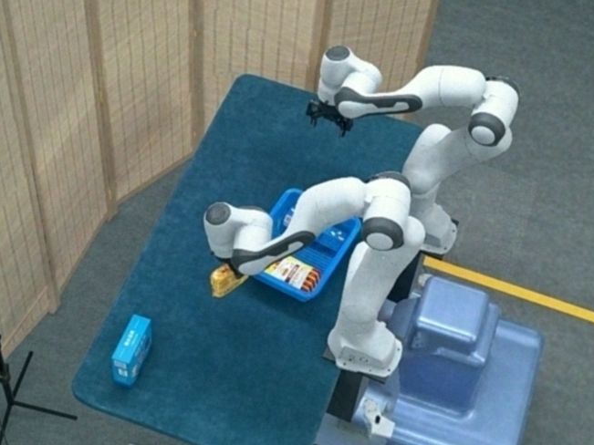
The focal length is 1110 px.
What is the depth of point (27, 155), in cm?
343.3
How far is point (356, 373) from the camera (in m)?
3.33
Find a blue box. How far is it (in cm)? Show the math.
Position in the image: (140, 341)
Opposite edges: (116, 382), (147, 318)
Apparent size = √((147 - 116)² + (382 - 318)²) = 71 px
Physical size ≈ 20.6 cm
Distance = focal length · physical size / apparent size = 1110 · 20.6 / 71 = 322.1 cm
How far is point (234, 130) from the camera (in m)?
3.78
